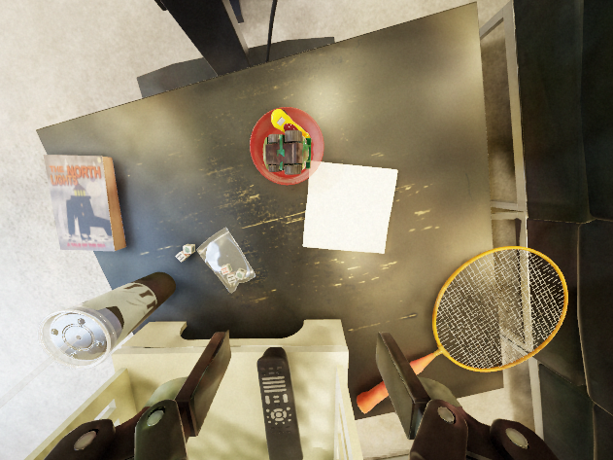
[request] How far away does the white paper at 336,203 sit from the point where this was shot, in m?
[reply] Roughly 0.381 m.
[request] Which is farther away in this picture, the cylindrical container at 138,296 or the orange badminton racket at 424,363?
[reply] The orange badminton racket lies farther out.
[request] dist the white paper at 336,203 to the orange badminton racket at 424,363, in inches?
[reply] It's about 15.8 in.
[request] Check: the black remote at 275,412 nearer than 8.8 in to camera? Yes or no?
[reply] no
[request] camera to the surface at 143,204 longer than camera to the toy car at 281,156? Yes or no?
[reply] yes
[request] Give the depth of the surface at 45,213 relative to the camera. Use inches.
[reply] Roughly 30.3 in from the viewpoint.
